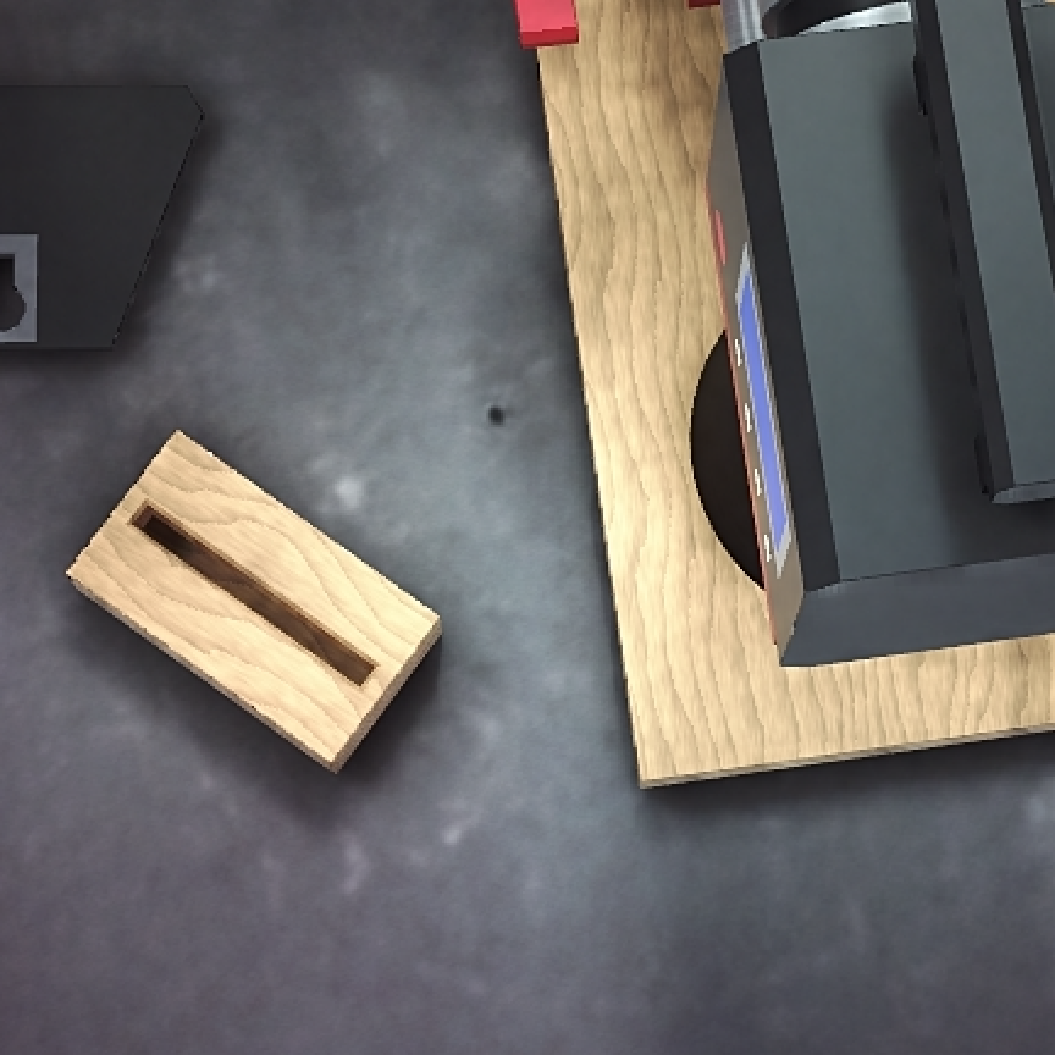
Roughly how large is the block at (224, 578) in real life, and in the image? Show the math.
True size ≈ 7.4 cm
Edges: (119, 503), (392, 699)
Apparent size = √((392 − 119)² + (699 − 503)²) = 336 px
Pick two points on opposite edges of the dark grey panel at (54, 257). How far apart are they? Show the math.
True size ≈ 6.2 cm
Edges: (54, 86), (54, 351)
Apparent size = 351 − 86 = 265 px
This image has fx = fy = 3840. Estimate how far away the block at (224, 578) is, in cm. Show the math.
Distance from the camera = focal length × true size ÷ apparent size = 3840 × 7.4 ÷ 336 = 84.6 cm
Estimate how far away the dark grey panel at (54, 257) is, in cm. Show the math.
Distance from the camera = focal length × true size ÷ apparent size = 3840 × 6.2 ÷ 265 = 89.8 cm
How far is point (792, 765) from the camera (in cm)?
85.9
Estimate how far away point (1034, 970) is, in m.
0.859
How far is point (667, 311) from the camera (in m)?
0.869
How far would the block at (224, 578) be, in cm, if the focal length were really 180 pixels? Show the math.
Distance from the camera = focal length × true size ÷ apparent size = 180 × 7.4 ÷ 336 = 4.0 cm
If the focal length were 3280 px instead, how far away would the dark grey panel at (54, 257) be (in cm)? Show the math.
Distance from the camera = focal length × true size ÷ apparent size = 3280 × 6.2 ÷ 265 = 76.7 cm
